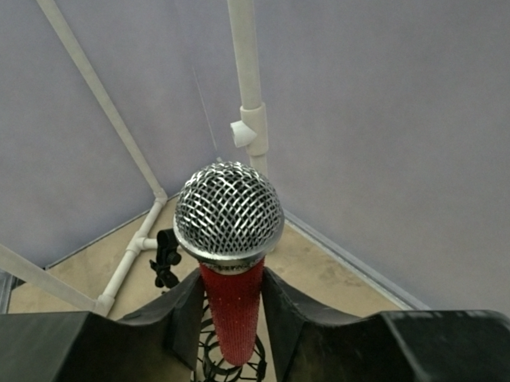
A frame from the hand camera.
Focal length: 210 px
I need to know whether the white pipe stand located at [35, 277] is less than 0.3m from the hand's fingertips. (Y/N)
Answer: N.
